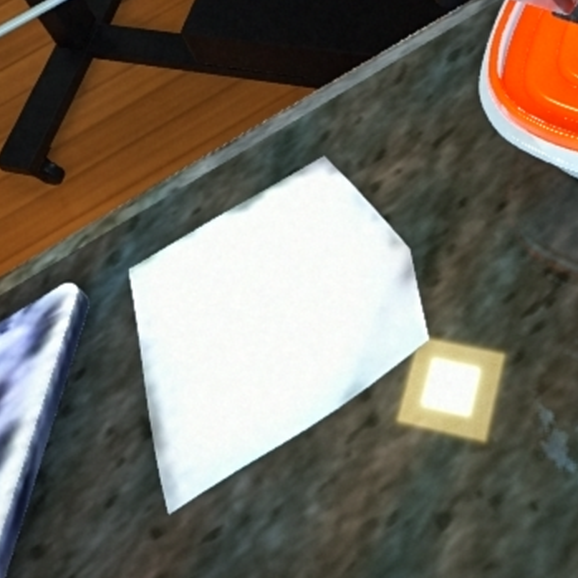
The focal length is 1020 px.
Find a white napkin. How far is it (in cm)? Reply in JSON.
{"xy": [231, 293], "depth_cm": 65.6}
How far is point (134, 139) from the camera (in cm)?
189.3
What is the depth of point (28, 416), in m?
0.615
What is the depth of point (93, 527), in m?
0.596
